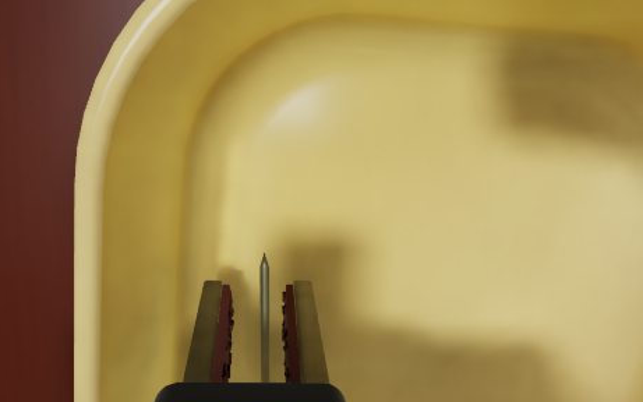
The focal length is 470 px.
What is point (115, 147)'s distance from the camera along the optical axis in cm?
8.6

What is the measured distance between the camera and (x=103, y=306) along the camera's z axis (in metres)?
0.09

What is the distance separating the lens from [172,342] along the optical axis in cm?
14.1

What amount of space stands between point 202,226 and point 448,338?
0.09m

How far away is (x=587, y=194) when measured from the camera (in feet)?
0.50

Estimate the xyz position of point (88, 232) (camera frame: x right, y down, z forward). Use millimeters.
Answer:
(-44, 6, 84)

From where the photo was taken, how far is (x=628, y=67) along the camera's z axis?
5.44 inches

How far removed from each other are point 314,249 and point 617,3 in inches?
3.75

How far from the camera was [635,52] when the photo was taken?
0.436 feet

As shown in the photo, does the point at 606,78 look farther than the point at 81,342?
Yes

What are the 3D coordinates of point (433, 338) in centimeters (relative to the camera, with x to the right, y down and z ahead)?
(3.5, 4.5, 15.9)

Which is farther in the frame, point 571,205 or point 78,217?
point 571,205

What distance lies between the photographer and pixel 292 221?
0.485ft

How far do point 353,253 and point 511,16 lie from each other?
7.7cm

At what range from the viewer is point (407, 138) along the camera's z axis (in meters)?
0.14

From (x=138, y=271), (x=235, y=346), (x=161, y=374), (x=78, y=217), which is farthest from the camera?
(x=235, y=346)

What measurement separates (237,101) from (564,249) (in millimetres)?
109
